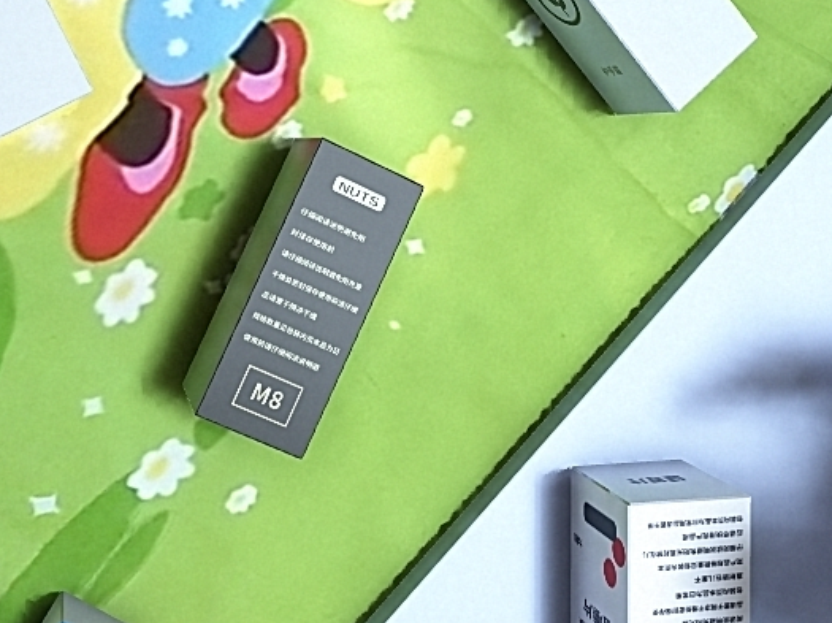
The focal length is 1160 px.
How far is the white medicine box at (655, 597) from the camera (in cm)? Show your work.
Real size ≈ 5.5 cm
Edges: (570, 597), (749, 597)
Size in pixels = 749 - 570 = 179 px
Depth = focal length · real size / size in pixels = 1160 · 5.5 / 179 = 35.6 cm
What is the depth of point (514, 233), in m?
0.376
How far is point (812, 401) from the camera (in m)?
0.386
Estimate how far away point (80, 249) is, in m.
0.347
